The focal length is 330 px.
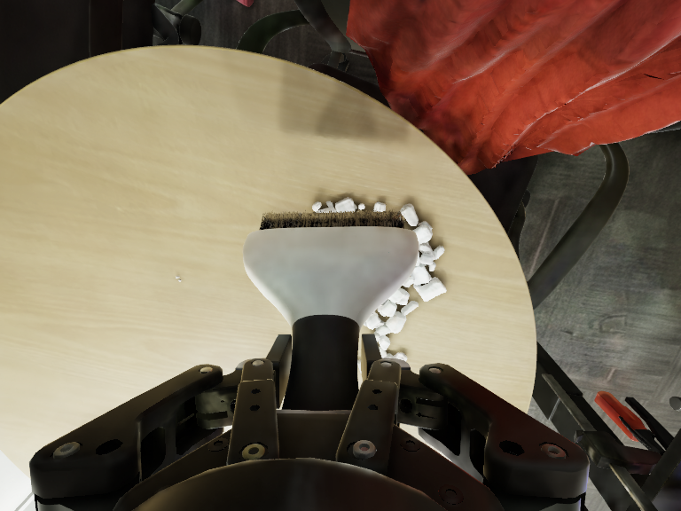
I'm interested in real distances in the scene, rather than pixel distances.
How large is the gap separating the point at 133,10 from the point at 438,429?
751mm

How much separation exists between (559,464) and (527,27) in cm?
28.9

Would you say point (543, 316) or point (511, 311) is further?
point (543, 316)

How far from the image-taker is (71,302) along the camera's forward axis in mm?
474

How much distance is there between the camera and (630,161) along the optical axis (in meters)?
1.038

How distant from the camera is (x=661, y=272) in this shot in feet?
3.781

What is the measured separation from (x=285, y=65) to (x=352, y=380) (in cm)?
34.1

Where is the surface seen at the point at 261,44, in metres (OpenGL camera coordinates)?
(-0.104, 0.275, -0.432)

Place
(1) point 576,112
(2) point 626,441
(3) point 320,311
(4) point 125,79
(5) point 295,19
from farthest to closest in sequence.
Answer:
(2) point 626,441, (5) point 295,19, (4) point 125,79, (1) point 576,112, (3) point 320,311

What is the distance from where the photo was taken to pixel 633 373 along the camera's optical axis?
129.4cm

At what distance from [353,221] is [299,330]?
6.14 inches

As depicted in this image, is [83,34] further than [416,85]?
Yes

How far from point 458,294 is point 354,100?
27.3 cm

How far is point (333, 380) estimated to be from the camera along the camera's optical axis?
0.142 meters

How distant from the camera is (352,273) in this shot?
0.208 meters

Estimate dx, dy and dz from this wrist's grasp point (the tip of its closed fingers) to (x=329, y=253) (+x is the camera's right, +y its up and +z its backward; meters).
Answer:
(-0.001, 0.054, -0.056)

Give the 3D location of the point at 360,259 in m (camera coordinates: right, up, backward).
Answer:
(0.014, -0.003, -0.225)

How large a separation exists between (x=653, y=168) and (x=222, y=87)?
1.306 metres

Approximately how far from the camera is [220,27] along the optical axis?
3.220 ft

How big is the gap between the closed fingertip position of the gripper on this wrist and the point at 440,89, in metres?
0.318

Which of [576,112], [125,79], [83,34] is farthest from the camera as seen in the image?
[83,34]

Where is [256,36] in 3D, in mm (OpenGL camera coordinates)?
(-108, 282, -427)

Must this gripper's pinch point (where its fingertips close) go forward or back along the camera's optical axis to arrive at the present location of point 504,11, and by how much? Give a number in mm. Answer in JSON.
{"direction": "forward", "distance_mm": 68}

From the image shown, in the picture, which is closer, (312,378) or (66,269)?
(312,378)

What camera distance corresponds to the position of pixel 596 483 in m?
0.550

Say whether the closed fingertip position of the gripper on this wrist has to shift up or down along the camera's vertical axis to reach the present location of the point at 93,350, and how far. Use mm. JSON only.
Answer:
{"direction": "down", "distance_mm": 92}

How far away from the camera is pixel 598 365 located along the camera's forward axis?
50.82 inches
